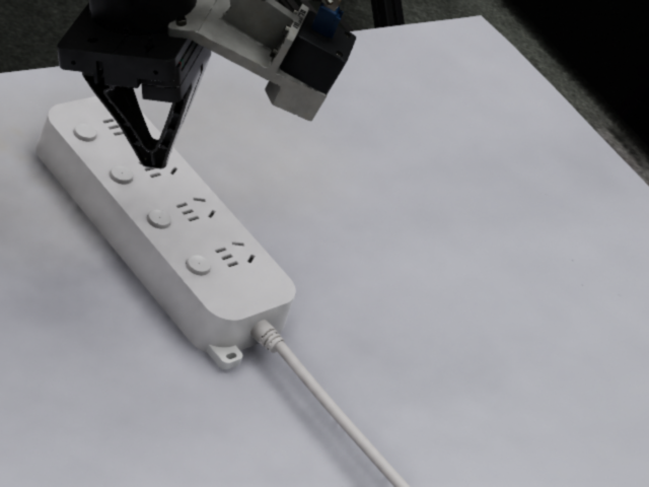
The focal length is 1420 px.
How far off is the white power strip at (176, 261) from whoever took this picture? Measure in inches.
33.3in.
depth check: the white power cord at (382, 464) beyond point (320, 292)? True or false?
False.
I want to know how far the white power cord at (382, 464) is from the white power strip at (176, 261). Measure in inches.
6.8in.
